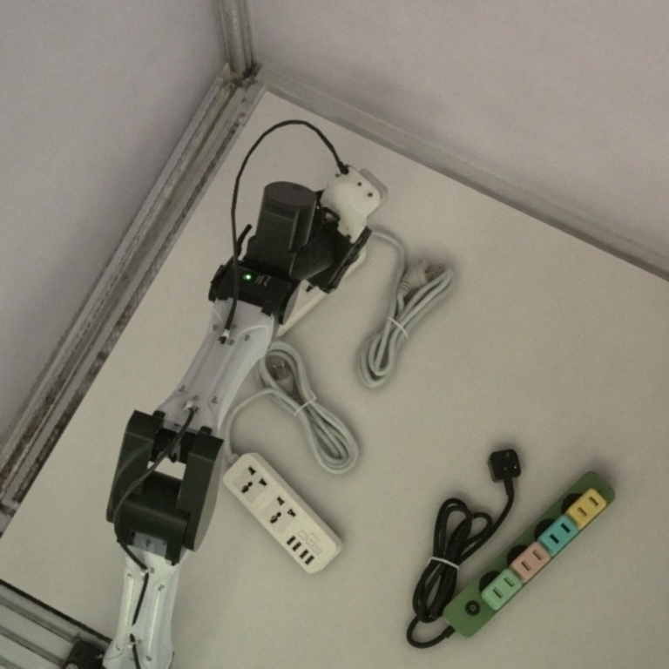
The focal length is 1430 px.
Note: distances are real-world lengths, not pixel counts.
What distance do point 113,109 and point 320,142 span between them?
319mm

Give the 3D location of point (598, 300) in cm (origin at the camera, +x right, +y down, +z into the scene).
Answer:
(32.9, -4.3, 178.3)

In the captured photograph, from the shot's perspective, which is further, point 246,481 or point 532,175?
point 532,175

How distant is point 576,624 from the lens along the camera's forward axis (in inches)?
65.79

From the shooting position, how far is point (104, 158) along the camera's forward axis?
1.67 meters

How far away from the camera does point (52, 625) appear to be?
5.519 ft

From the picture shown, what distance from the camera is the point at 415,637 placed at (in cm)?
166.8

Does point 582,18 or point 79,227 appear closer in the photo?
point 582,18

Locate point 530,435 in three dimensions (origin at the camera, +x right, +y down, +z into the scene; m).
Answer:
(0.239, 0.123, 1.734)

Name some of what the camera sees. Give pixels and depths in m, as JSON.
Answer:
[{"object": "white power strip", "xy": [307, 532], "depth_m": 1.663}, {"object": "pink plug block", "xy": [531, 563], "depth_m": 1.613}, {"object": "green plug block", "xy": [503, 584], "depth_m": 1.607}]

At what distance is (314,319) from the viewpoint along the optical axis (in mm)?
1778

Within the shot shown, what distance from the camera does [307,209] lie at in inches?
59.35

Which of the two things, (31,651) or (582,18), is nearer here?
(582,18)

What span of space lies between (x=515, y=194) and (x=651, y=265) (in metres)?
0.20

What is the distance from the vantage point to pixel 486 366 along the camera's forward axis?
175.9cm

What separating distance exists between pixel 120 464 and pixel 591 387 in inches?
26.00

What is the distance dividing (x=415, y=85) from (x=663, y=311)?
1.366 ft

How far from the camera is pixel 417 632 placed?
5.477 feet
